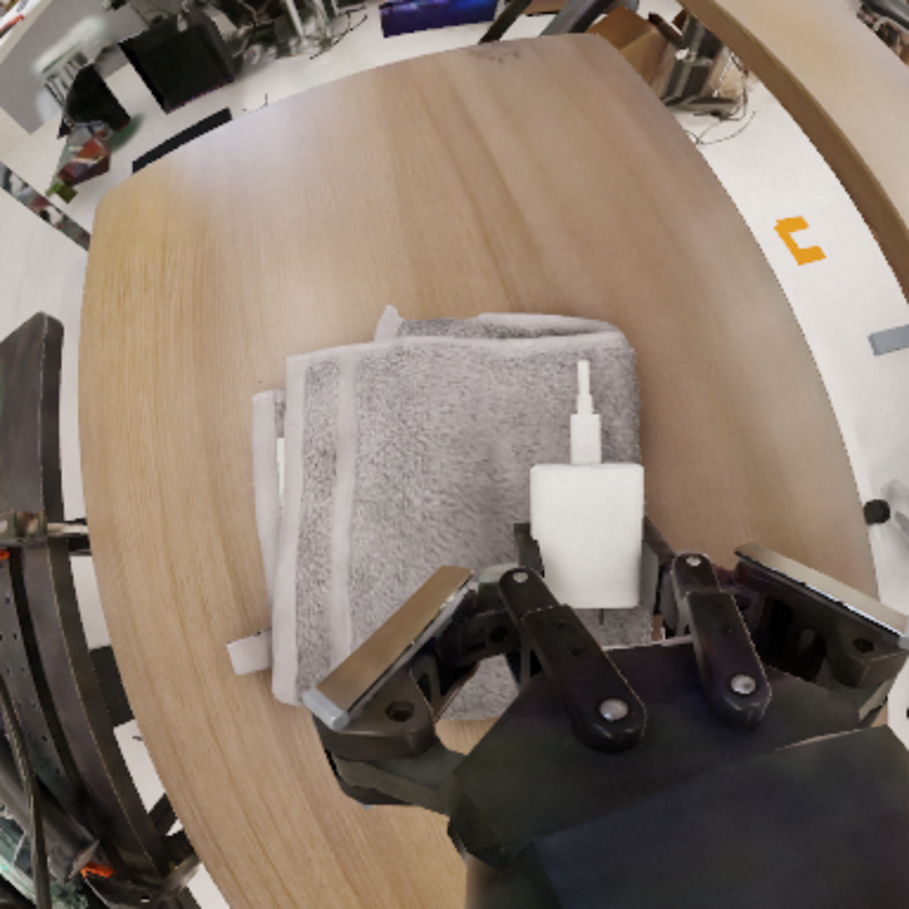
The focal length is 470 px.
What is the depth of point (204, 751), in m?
0.197
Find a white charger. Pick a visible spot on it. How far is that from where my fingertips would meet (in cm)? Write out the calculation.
Where the fingertips would meet: at (579, 540), depth ≈ 16.9 cm
White charger: at (578, 498), depth ≈ 14.6 cm
Forward = object depth - fingertip depth = 14.6 - 16.9 = -2.3 cm
Right of the fingertips ≈ -0.6 cm
Down from the fingertips ≈ -1.8 cm
Distance = √(forward² + right² + down²) = √((-2.3)² + (-0.6)² + (-1.8)²) = 3.0 cm
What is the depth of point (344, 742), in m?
0.071
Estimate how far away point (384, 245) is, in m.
0.237
